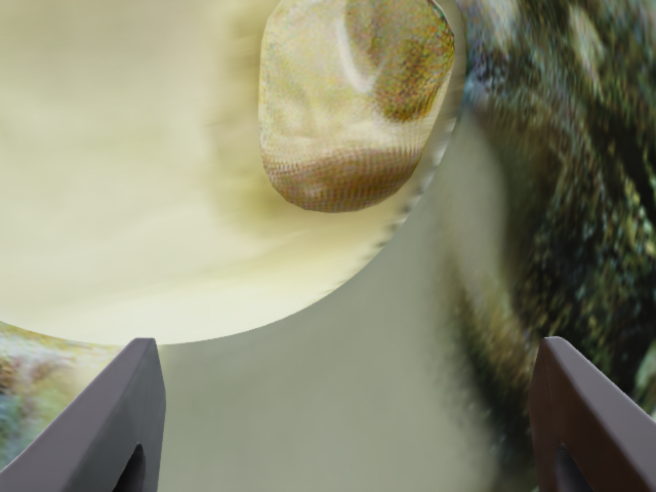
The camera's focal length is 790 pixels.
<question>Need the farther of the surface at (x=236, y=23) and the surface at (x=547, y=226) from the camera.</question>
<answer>the surface at (x=236, y=23)</answer>
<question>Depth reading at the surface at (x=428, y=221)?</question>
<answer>about 0.244 metres</answer>
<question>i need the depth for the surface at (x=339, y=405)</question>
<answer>about 0.232 metres</answer>
